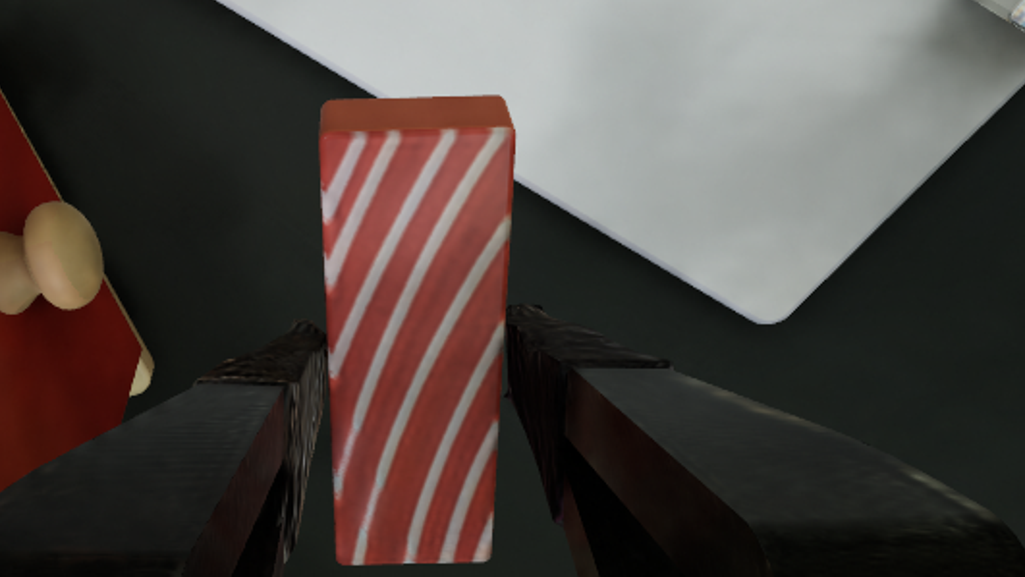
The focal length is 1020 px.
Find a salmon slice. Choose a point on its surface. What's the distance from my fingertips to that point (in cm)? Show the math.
Where the fingertips would meet: at (412, 333), depth ≈ 15.2 cm
Salmon slice: at (398, 209), depth ≈ 12.9 cm
Ahead = object depth - fingertip depth = 12.9 - 15.2 = -2.3 cm
Right of the fingertips ≈ -0.2 cm
Down from the fingertips ≈ -1.9 cm
Straight-line distance = √(ahead² + right² + down²) = √((-2.3)² + (-0.2)² + (-1.9)²) = 3.0 cm
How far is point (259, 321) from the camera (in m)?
0.299
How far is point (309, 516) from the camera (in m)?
0.339
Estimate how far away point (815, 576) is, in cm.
7.3
